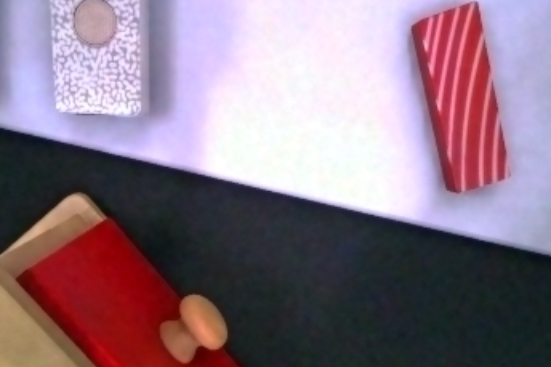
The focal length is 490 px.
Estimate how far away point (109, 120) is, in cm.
22.2
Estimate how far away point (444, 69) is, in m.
0.202
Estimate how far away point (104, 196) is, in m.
0.237
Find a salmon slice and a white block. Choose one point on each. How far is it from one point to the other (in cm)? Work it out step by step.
Salmon slice: at (471, 116), depth ≈ 20.6 cm
White block: at (108, 8), depth ≈ 19.2 cm
Offset in the image plane ≈ 15.5 cm
Depth offset = 20.6 − 19.2 = 1.4 cm
Distance = √(offset in the image plane² + depth offset²) = √(15.5² + 1.4²) = 15.6 cm
